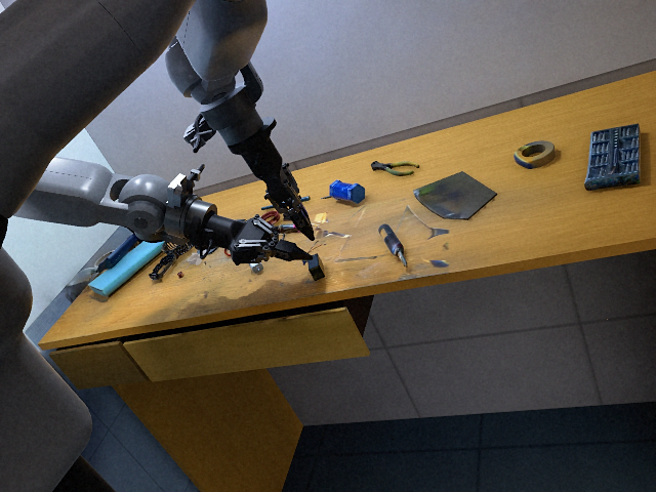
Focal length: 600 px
am i right that the screwdriver bit case at (619, 153) is further from camera than the black fan housing at (167, 259)
True or false?
False
what depth is the spot at (181, 425) at
Reply in plain English.
From the lens, the spot at (181, 425) is about 1.454 m away.
The dark flat slab at (461, 189) is how far from the camera? Reply in plain English.
The depth at the dark flat slab at (461, 189) is 0.995 m.
Estimate the real-world distance between the spot at (214, 286) and the black fan housing at (167, 259). Reply in plain English.
The direct distance between the spot at (214, 286) and the black fan housing at (167, 259) works out to 0.192 m.
Determine whether the light blue rectangular block at (133, 267) or the spot at (214, 286) is closer to the camera. Reply in plain English.
In the comparison between the light blue rectangular block at (133, 267) and the spot at (214, 286), the closer to the camera is the spot at (214, 286).
Camera distance of the spot at (506, 208)? Reply in plain English.
Measured from the camera, the spot at (506, 208) is 0.903 m away.
